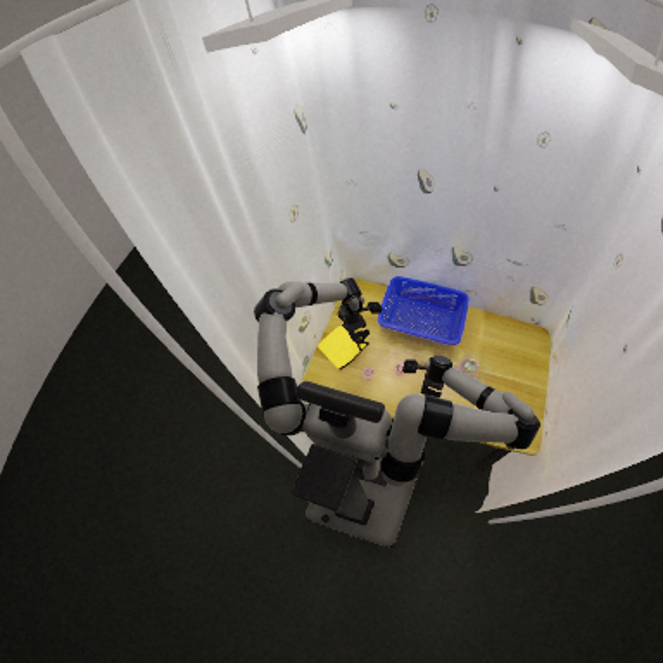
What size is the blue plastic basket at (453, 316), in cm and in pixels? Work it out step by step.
Physical span ≈ 34.3 cm
Edge pixels: (383, 300), (466, 320)
Apparent span = √((466 - 383)² + (320 - 300)²) = 85 px
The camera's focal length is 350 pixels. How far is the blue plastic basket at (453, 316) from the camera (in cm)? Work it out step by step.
Distance = focal length × physical span / apparent span = 350 × 34.3 / 85 = 141.2 cm
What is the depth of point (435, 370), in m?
0.91
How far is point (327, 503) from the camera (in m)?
0.69
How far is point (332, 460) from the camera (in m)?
0.74
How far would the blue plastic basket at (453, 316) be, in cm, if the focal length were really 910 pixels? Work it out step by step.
Distance = focal length × physical span / apparent span = 910 × 34.3 / 85 = 367.2 cm
